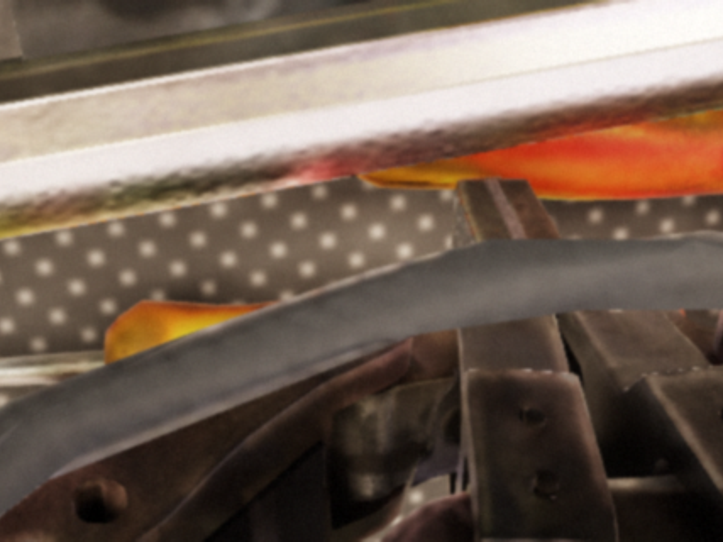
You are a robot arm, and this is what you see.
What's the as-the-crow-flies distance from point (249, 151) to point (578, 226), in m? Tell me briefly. Straight-line distance, point (249, 151) to point (578, 226): 0.09 meters.
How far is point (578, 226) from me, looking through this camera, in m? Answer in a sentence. The camera depth at point (578, 226) is 0.20 meters.
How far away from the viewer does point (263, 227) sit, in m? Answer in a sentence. From the look of it, point (263, 227) is 0.19 meters from the camera.
